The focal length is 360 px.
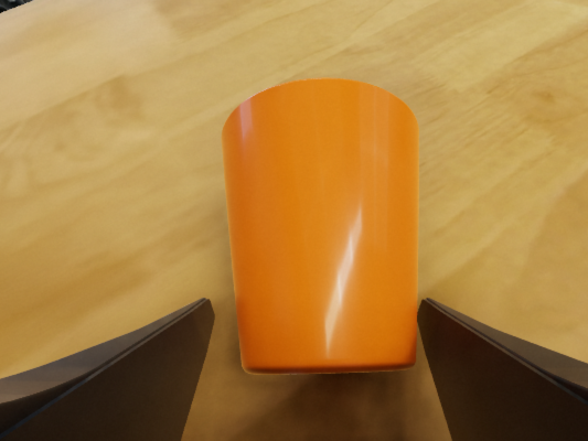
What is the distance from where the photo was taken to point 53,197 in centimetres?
20.0

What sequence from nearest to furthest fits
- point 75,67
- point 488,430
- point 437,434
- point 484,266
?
point 488,430 → point 437,434 → point 484,266 → point 75,67

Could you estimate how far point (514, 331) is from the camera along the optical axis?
136mm

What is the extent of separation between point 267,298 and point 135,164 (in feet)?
0.472

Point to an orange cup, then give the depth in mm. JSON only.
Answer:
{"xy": [332, 140], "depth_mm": 103}

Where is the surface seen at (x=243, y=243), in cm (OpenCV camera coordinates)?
(-1.5, 0.7, 10.9)

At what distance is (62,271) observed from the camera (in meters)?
0.176

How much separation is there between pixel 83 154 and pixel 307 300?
18.3 centimetres

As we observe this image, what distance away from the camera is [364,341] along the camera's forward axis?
91 millimetres

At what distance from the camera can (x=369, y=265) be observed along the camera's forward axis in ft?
0.315

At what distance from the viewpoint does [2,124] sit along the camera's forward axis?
236mm

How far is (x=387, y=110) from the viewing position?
11.1 centimetres

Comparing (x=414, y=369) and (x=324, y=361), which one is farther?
(x=414, y=369)

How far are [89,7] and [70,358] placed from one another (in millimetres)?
325

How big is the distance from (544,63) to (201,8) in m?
0.243

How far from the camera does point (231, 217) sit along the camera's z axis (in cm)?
11.9

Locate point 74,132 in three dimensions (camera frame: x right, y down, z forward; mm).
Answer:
(-132, -53, 224)

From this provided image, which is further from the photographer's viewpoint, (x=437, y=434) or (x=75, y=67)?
(x=75, y=67)
